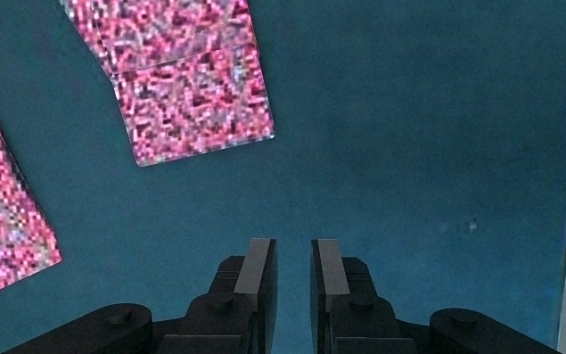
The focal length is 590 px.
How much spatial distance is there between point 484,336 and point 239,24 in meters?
0.268

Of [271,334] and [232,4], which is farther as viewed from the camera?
[232,4]

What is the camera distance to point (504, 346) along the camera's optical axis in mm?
99

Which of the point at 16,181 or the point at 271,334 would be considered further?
the point at 16,181

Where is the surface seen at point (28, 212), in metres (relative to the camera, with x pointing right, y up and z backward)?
(-0.158, -0.022, -0.366)

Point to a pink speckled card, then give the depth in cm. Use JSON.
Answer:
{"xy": [225, 92], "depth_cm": 34.5}

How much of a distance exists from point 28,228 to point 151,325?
0.960 feet

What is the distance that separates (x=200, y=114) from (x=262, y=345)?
241mm

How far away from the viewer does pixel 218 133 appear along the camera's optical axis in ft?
1.154

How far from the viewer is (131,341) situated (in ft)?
0.341

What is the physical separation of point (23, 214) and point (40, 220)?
11mm

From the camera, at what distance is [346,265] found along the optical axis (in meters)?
0.147

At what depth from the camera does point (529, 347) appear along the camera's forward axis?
0.324 ft

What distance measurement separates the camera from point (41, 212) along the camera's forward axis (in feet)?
1.203

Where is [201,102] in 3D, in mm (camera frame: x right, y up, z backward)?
(-48, 44, -347)

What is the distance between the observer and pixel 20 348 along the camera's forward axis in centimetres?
9.8

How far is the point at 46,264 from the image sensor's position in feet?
1.232

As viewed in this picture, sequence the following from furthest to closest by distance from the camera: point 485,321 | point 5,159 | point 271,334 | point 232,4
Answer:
1. point 5,159
2. point 232,4
3. point 271,334
4. point 485,321
